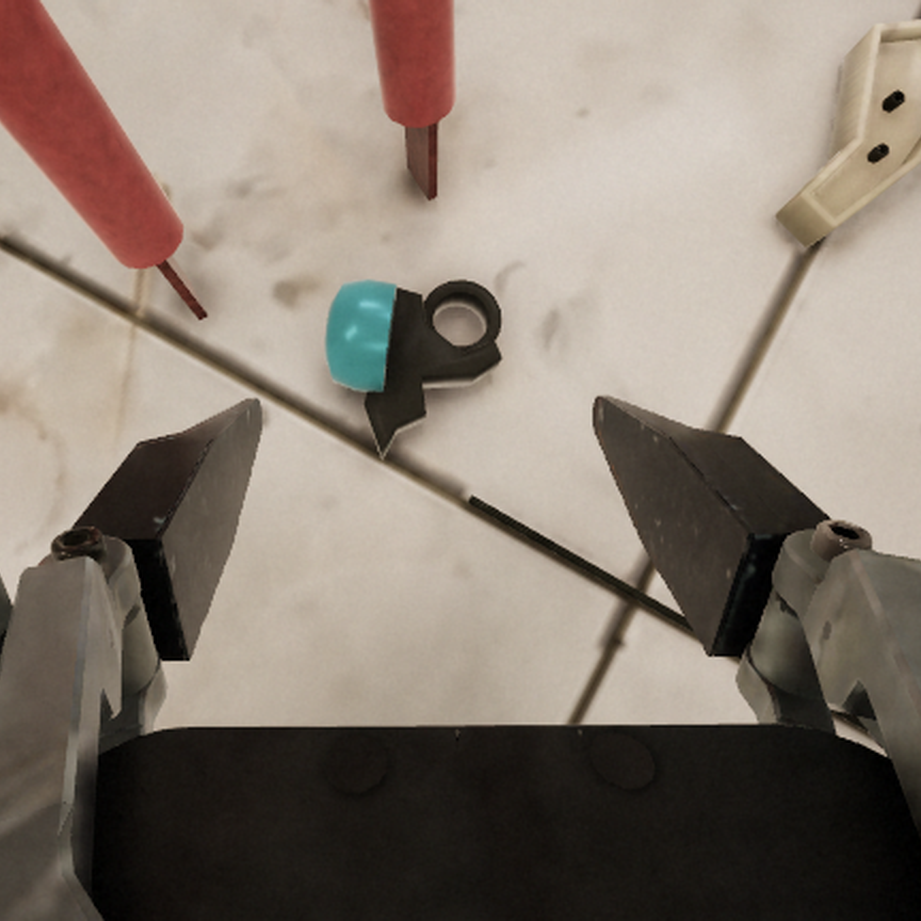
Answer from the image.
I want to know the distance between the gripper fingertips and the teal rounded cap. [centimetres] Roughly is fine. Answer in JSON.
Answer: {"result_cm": 4}
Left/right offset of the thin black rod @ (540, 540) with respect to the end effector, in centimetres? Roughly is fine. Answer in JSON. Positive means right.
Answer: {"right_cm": 4}
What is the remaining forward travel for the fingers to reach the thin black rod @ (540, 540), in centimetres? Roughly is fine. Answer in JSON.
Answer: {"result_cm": 3}
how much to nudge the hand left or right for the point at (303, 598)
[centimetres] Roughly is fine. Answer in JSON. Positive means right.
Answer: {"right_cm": -3}
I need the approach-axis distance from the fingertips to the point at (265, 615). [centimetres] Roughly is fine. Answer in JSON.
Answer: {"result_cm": 2}
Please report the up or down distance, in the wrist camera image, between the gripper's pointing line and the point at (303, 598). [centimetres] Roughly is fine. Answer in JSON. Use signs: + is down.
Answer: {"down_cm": 8}
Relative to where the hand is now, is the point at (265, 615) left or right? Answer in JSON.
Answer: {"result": "left"}
